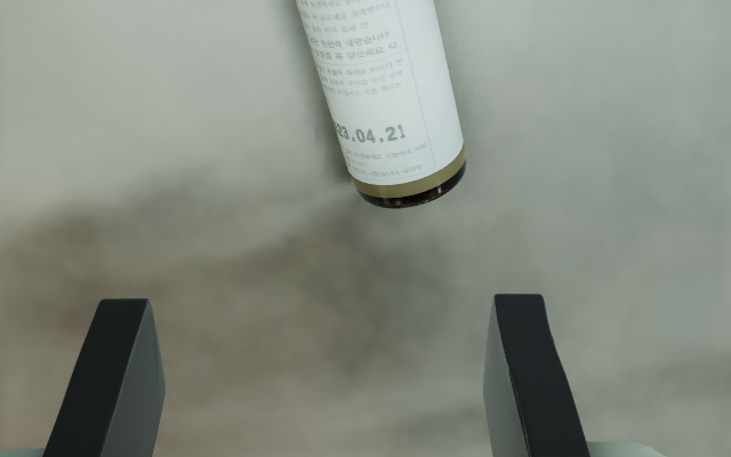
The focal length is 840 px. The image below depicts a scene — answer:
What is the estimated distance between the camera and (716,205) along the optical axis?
0.19 metres

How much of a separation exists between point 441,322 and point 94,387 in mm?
115

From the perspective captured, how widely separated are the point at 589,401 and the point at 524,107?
0.301ft

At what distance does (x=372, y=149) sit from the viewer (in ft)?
0.52

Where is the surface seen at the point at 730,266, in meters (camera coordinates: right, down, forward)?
(0.088, 0.009, 0.202)

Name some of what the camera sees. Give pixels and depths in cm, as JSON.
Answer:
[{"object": "white bottle", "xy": [403, 160], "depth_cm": 15.8}]

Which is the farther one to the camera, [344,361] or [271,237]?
[344,361]

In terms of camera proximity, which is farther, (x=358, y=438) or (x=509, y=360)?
(x=358, y=438)

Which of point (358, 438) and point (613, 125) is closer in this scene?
point (613, 125)

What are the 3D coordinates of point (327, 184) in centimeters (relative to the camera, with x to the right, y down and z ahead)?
(-0.9, -1.0, 18.9)

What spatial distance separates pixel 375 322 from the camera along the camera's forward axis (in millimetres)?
212

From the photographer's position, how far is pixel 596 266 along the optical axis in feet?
0.66

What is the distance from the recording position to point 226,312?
21.0cm

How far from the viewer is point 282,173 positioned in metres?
0.19

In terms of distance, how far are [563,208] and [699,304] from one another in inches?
1.85

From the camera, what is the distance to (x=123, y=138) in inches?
7.17

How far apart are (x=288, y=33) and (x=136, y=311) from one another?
0.234 ft

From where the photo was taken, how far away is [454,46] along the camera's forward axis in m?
0.17
